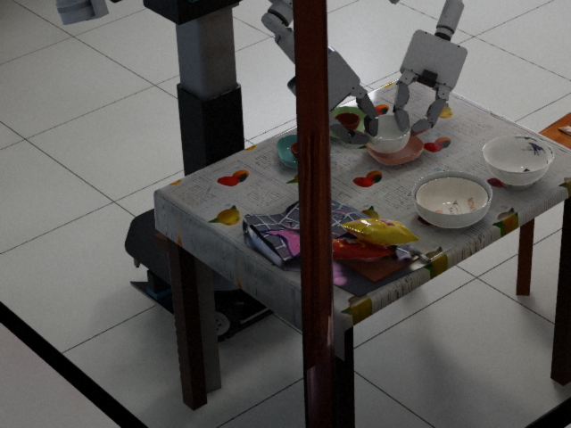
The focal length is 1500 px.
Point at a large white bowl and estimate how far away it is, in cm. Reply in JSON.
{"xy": [452, 221], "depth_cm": 368.6}
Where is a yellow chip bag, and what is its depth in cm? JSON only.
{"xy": [388, 234], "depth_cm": 355.1}
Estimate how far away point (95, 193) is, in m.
5.310
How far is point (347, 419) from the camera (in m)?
3.717
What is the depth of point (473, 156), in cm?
402.4
